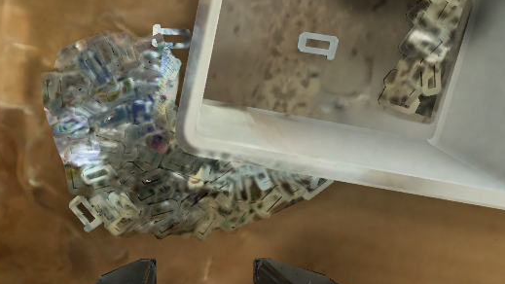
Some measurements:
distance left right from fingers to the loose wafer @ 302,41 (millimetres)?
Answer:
32 millimetres right
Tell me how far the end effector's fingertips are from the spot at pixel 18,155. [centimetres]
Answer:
7.8 centimetres
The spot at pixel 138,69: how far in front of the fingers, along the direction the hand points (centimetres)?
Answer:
5.4 centimetres
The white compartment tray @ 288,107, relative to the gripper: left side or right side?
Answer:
right
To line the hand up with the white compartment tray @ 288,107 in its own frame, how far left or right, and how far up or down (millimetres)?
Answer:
29 millimetres right and 20 millimetres up
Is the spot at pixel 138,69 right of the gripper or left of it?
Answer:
left
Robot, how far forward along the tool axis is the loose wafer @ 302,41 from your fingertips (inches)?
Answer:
2.1 inches
